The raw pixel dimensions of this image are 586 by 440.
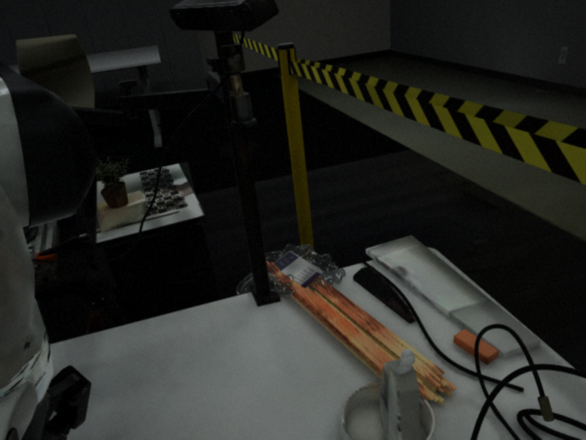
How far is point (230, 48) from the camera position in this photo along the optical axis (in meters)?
0.51

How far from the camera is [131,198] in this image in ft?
3.50

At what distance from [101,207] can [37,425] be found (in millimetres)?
788

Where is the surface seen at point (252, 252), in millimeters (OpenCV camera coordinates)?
(-62, 50, 684)

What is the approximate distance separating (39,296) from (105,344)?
0.25m

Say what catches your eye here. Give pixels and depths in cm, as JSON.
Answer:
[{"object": "beige block", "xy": [137, 200], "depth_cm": 105.4}, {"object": "flat black slab", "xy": [383, 292], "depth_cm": 69.4}, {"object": "long flat grey slab", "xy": [486, 312], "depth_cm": 63.2}, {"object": "potted plant", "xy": [120, 196], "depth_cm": 101.3}]

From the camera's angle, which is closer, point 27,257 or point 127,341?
point 27,257

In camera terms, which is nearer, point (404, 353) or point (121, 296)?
point (404, 353)

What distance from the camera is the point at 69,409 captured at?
415 mm

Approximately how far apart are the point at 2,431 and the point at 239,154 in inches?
16.59

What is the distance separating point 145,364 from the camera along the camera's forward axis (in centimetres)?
62.8

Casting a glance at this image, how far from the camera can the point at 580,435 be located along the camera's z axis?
46.8 centimetres

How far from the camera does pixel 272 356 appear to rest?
61.6 centimetres

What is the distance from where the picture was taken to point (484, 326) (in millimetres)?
609

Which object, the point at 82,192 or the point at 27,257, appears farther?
the point at 82,192

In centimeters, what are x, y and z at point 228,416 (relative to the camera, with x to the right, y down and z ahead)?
(-7.7, 23.5, 53.6)

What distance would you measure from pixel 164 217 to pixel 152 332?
0.41 meters

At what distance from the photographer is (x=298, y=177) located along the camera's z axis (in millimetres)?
1953
